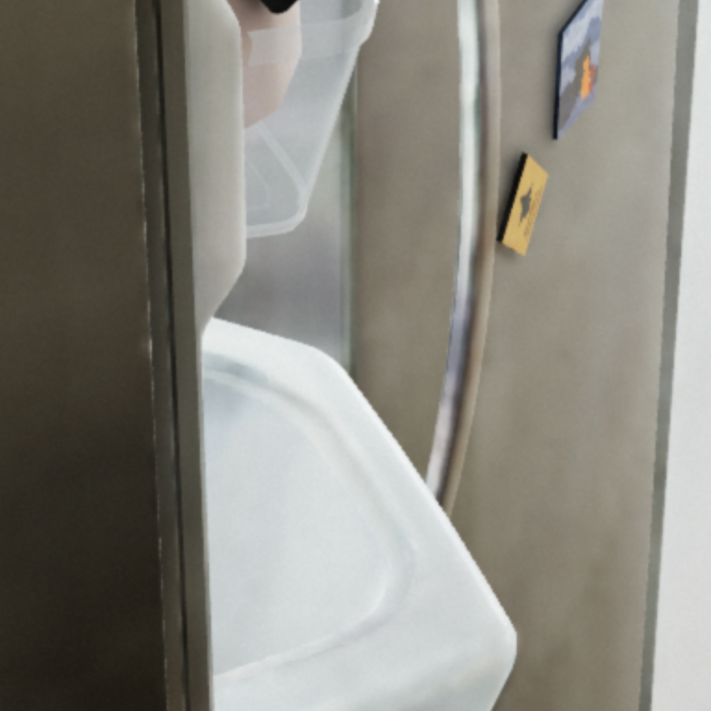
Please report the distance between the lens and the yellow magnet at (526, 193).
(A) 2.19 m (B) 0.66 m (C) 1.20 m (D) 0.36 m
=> (A)
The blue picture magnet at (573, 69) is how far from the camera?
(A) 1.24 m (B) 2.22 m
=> (B)
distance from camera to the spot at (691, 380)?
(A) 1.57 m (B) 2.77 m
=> (B)
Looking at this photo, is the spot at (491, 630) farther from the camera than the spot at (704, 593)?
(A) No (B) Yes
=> (A)
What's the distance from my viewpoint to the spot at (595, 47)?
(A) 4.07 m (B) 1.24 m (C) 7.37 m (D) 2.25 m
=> (D)
